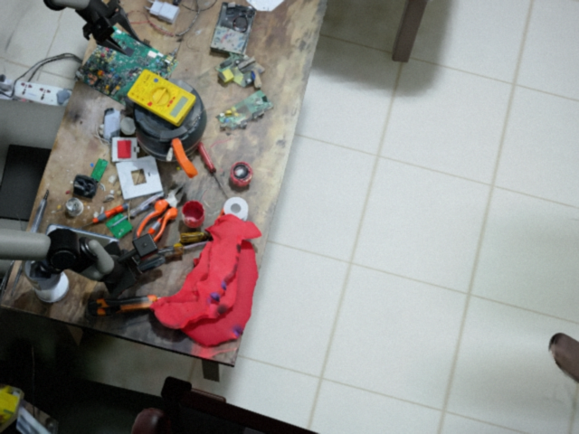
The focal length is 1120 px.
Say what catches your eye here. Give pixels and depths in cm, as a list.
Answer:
- white phone charger [165, 12]: 263.1 cm
- white switch cover plate [128, 185]: 249.5 cm
- red cloth [202, 302]: 236.2 cm
- yellow multimeter [144, 93]: 243.1 cm
- green circuit board [256, 106]: 257.8 cm

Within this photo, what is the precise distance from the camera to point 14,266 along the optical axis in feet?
7.971

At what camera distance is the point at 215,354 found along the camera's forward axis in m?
2.386

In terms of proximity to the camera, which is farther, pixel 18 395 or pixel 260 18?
pixel 260 18

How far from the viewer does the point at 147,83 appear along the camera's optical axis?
243.7 cm

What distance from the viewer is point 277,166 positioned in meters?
2.538

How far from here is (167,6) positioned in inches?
103.76

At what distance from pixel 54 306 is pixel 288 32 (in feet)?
2.764

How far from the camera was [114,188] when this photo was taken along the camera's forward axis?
8.205 feet

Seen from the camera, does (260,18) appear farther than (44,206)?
Yes

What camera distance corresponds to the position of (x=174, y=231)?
247.4 centimetres

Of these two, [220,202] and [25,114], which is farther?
[25,114]

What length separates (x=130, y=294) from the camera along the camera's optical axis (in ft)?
7.945

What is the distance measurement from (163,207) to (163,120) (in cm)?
19.1

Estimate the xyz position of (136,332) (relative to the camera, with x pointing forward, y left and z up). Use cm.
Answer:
(239.4, 32.7, -24.6)

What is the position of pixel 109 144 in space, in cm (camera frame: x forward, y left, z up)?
(253.3, 40.7, 16.4)

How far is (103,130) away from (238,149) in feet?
1.005

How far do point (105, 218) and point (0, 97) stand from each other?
0.763m
